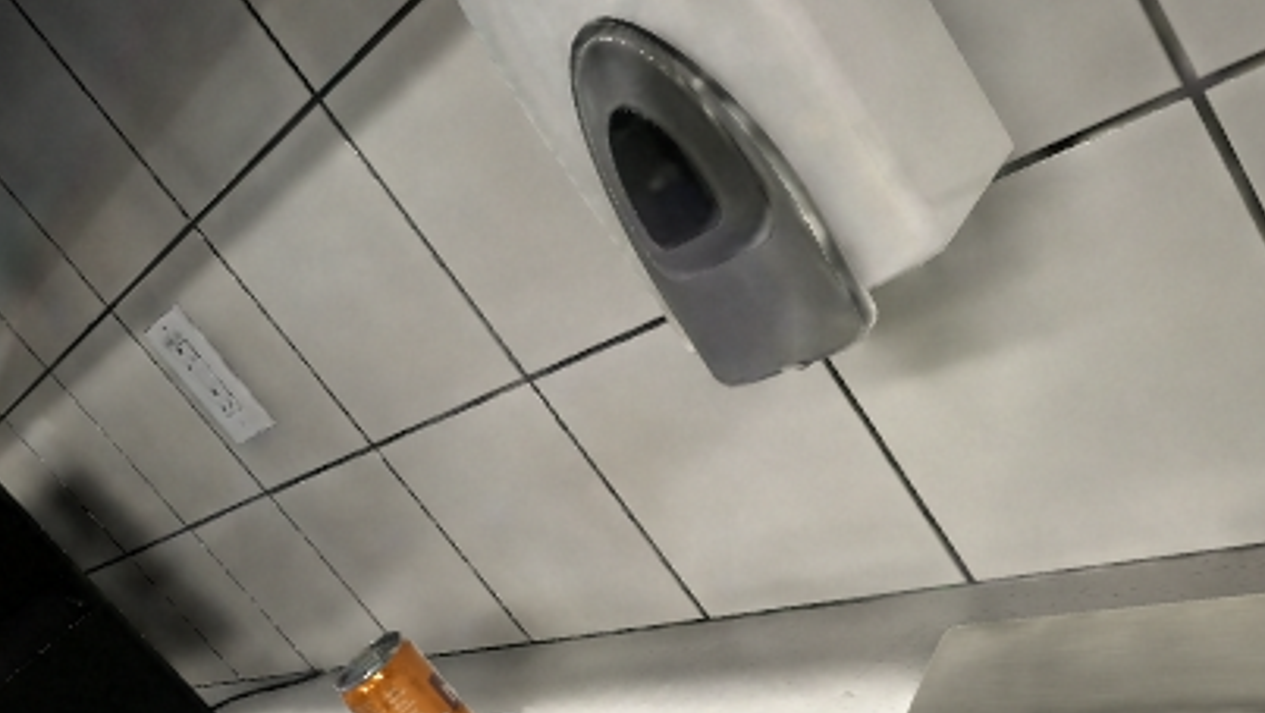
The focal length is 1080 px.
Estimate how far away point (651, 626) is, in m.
0.754
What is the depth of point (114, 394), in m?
0.995
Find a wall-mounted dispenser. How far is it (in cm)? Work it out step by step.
Location: (657, 146)
Edge pixels: (599, 16), (809, 366)
Apparent size = √((809 - 599)² + (366 - 16)²) = 408 px
Actual size ≈ 14.1 cm
Distance from the camera = focal length · actual size / apparent size = 1080 · 14.1 / 408 = 37.3 cm
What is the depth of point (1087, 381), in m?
0.463
